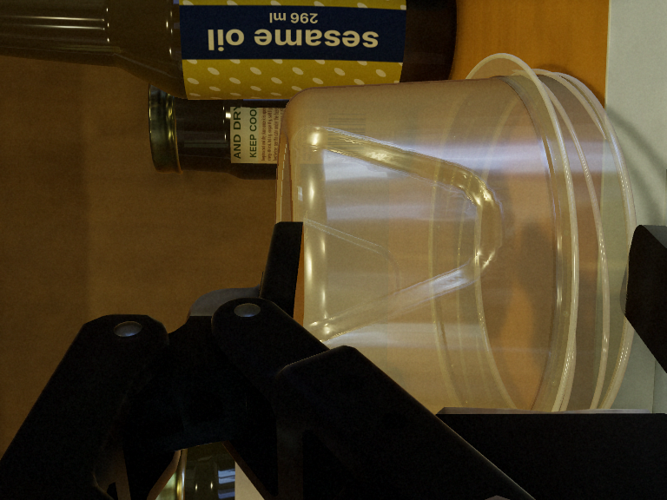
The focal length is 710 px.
which nearer pixel column 48, row 161 or pixel column 325, row 463	Pixel column 325, row 463
which nearer pixel column 474, row 495 or pixel column 280, row 406	Pixel column 474, row 495
sensor-to-pixel column 17, row 471 distance	8.3 cm
camera range to pixel column 341, row 456	8.6 cm
pixel column 280, row 406 → pixel column 17, row 471 length	3.4 cm
pixel column 302, row 474 distance from viewpoint	9.8 cm
